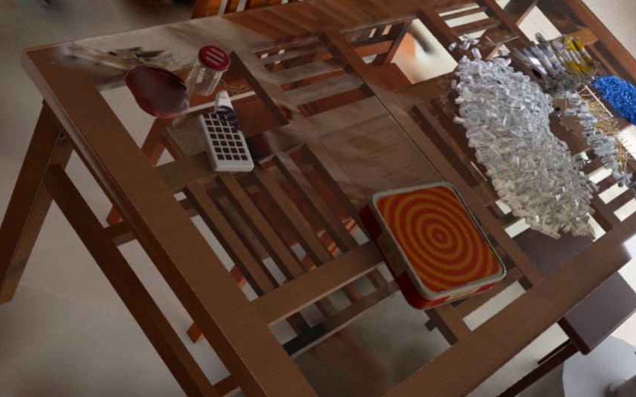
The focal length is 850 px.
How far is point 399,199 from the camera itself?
1651mm

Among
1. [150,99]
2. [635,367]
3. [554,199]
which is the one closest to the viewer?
[150,99]

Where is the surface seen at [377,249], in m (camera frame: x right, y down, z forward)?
(0.113, 0.097, 1.609)

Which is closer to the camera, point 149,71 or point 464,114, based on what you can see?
point 149,71

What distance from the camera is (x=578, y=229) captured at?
6.361 ft

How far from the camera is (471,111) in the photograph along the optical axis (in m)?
2.034

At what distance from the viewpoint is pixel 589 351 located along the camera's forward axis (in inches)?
88.05

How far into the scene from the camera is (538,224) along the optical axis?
187.5cm

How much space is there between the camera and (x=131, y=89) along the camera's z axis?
1.535 metres

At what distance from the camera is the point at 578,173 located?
208.4 cm

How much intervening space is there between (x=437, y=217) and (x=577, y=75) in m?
0.905

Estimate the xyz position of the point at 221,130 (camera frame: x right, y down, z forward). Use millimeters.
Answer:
(-178, -125, 1587)

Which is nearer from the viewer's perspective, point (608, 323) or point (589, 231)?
point (589, 231)

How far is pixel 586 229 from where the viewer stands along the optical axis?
1.946 m

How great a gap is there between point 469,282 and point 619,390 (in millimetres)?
1064

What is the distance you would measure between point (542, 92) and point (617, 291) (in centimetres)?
66.3

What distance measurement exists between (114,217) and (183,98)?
82.8 centimetres
